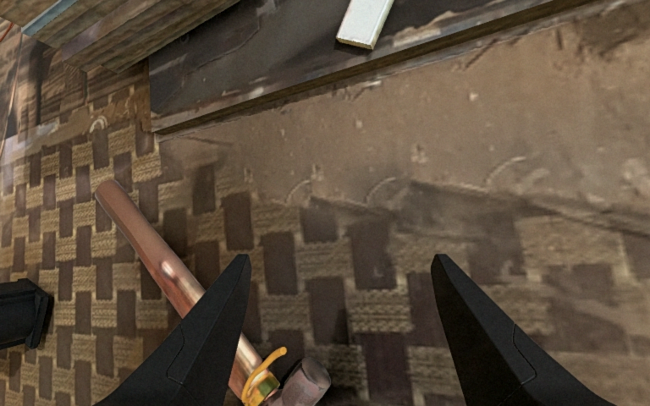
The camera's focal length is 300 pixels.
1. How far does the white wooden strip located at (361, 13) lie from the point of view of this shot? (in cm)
About 20.3 centimetres from the camera.
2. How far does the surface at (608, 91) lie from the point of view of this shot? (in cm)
The depth is 16.3 centimetres.
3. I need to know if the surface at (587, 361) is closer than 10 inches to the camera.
yep
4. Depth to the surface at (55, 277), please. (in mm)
I'd say 364 millimetres.
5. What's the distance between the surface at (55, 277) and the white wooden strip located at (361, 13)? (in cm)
Just about 44.4 centimetres.
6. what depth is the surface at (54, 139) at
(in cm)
Approximately 39.0 centimetres.
